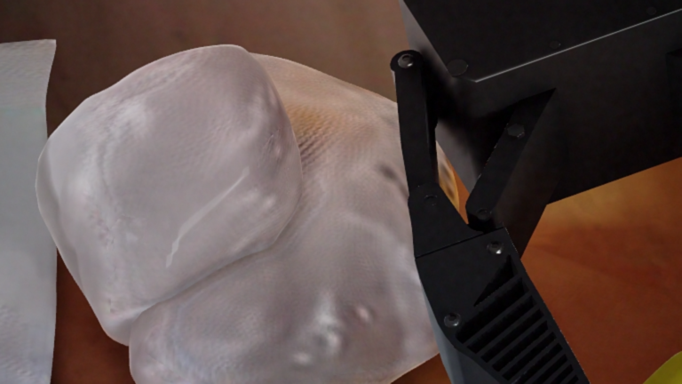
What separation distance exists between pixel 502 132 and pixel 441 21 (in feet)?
0.100

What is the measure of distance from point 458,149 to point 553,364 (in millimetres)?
91

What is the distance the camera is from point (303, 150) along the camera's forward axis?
3.052 ft

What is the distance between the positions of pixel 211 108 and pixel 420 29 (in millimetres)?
336

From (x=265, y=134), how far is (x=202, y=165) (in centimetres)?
2.7

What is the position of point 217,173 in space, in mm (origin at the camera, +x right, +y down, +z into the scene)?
(-47, -7, 869)

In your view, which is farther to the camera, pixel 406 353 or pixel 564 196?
pixel 406 353

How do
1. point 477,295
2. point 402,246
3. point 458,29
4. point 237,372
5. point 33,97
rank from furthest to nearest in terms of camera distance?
point 33,97
point 402,246
point 237,372
point 458,29
point 477,295

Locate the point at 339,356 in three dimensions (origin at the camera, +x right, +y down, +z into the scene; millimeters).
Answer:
(-1, 62, 867)

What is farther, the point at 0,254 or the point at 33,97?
the point at 33,97

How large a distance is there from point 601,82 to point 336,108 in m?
0.406

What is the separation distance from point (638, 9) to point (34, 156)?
1.722 feet

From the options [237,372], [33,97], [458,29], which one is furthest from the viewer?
[33,97]

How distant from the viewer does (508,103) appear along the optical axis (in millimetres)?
544

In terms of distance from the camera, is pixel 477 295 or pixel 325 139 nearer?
pixel 477 295

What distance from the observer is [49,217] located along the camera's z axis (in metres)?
0.890

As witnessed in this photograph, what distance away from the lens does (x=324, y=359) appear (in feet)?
2.837

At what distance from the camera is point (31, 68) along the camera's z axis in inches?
42.80

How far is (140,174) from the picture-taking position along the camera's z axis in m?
0.865

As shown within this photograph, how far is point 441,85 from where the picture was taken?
0.555m

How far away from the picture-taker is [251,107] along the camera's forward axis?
0.879m

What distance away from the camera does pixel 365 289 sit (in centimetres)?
88.7

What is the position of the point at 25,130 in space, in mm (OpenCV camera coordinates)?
(-144, -28, 1038)
